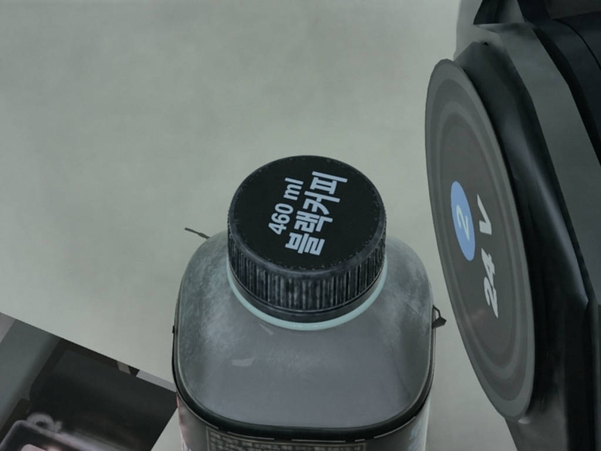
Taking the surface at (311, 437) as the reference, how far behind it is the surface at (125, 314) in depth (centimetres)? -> roughly 16.7cm
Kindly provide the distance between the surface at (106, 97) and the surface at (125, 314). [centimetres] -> roughly 9.3cm
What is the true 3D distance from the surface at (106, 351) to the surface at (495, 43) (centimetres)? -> roughly 44.7cm
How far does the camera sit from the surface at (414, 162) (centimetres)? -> roughly 81.5cm
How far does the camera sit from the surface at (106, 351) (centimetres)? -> roughly 76.7cm
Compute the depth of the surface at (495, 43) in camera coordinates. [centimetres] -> roughly 33.3cm
